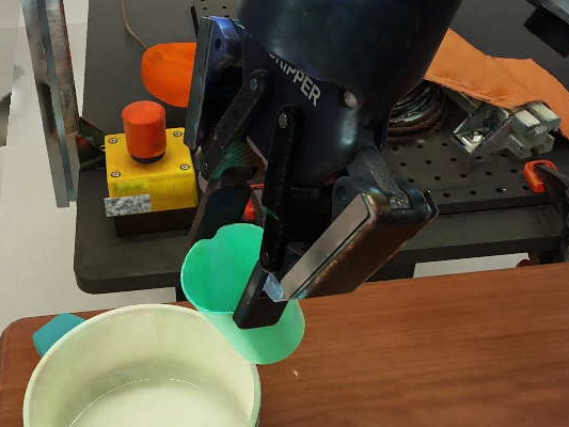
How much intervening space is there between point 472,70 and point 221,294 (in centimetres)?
48.1

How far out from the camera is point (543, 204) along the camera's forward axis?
70.4cm

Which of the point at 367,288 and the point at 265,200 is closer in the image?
the point at 265,200

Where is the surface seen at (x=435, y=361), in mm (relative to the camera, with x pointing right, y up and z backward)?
(100, -98, -503)

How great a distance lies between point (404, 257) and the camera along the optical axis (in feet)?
2.158

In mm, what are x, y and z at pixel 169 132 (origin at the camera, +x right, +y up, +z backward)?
(-103, 72, -673)

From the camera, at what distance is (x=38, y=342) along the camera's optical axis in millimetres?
429

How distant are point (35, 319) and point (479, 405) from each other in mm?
299

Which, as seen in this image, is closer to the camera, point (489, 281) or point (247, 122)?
point (247, 122)

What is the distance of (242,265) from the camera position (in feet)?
1.256

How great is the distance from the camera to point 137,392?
46.9 cm

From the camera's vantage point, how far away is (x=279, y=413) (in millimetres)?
467

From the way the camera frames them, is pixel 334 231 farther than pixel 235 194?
No

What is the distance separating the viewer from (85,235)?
652 millimetres

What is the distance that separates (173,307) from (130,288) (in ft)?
0.624

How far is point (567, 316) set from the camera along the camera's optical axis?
21.19 inches

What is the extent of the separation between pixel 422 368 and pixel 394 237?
0.253 metres
